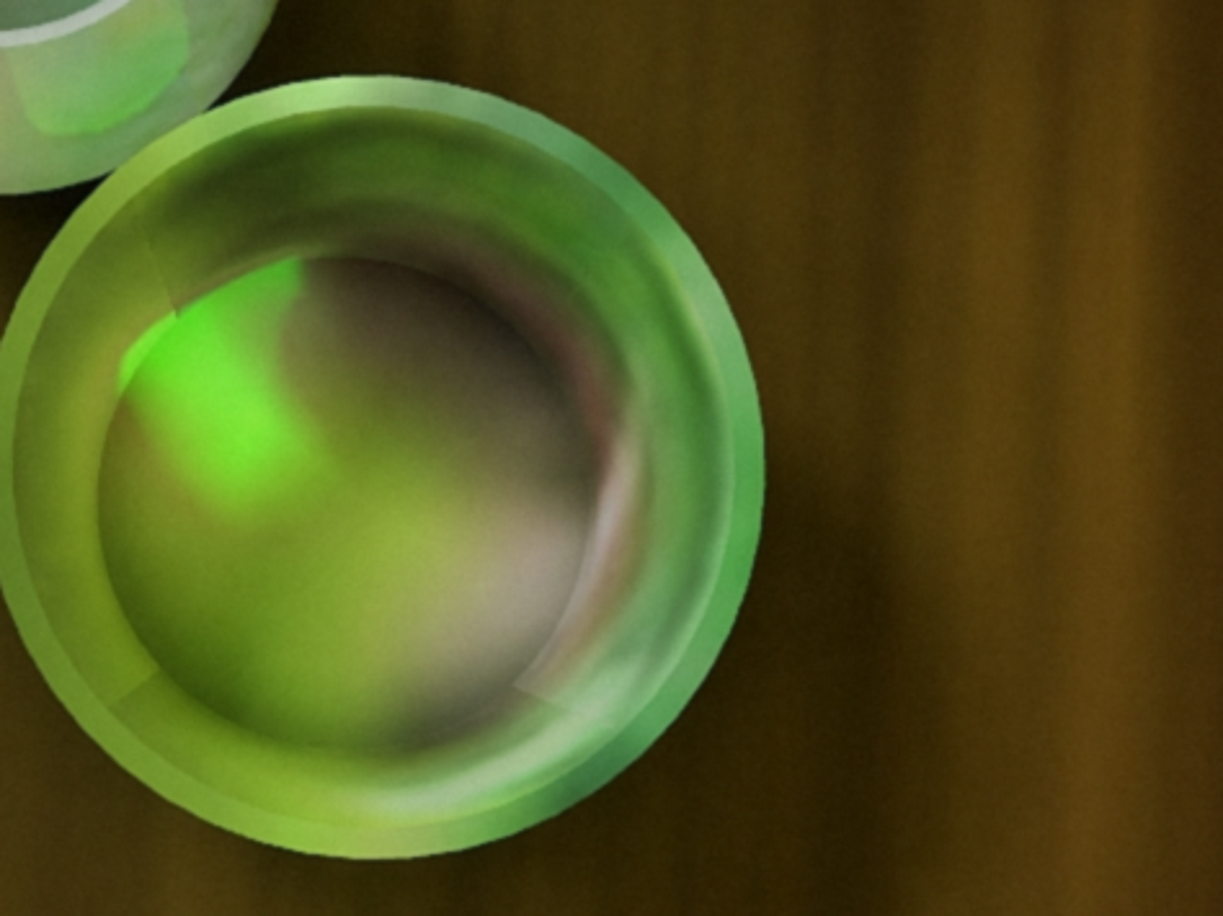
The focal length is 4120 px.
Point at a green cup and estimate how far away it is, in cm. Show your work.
Pixel: (447, 589)
Endpoints: (372, 78), (372, 858)
Size in pixels = 858 − 78 = 780 px
True size ≈ 7.5 cm
Depth = focal length × true size ÷ size in pixels = 4120 × 7.5 ÷ 780 = 39.6 cm
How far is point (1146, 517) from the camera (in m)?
0.444
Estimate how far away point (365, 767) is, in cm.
42.3
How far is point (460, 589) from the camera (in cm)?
43.6
